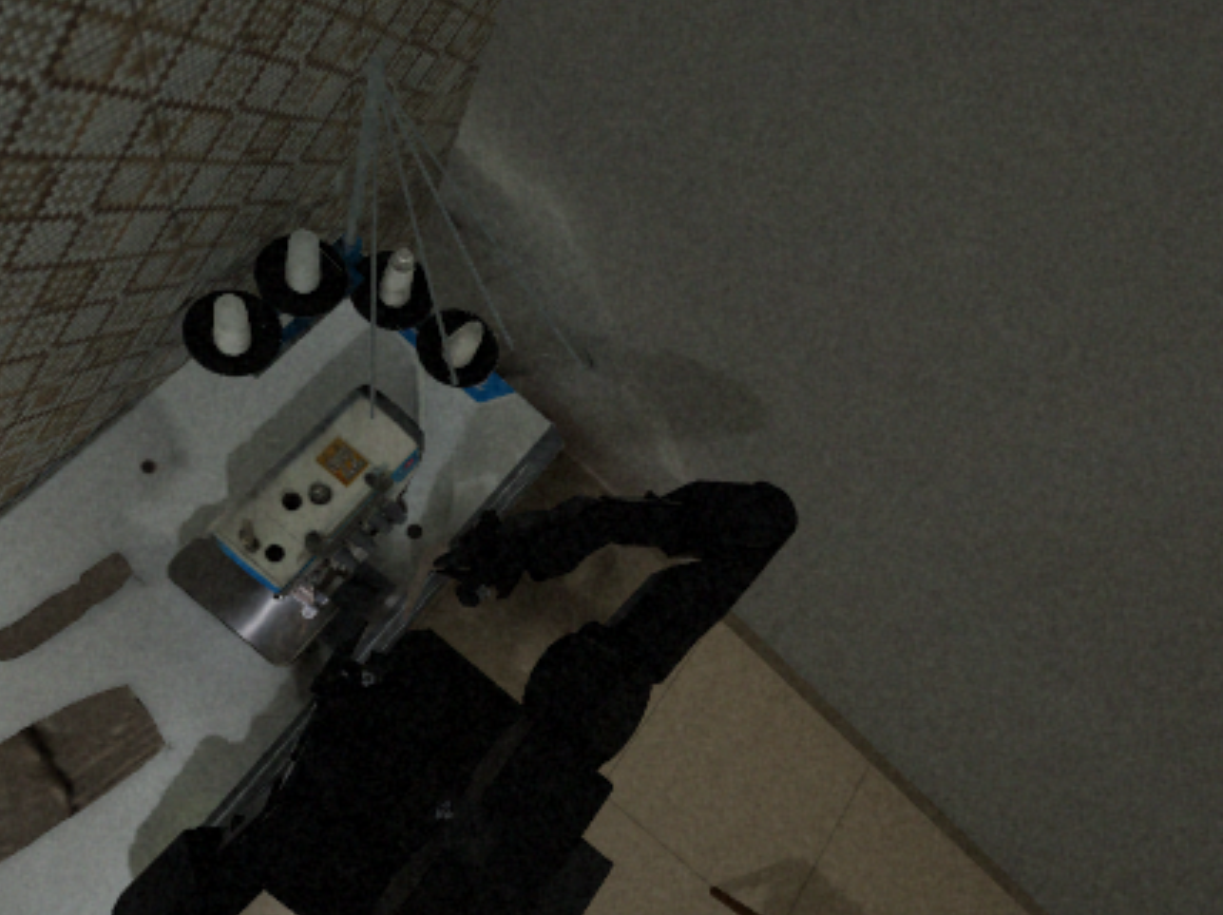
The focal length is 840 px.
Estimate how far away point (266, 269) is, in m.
1.224
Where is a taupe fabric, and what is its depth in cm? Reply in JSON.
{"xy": [18, 637], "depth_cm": 116.9}
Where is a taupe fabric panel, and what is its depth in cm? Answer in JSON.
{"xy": [27, 782], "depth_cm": 113.4}
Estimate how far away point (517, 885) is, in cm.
85.6
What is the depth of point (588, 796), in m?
0.904
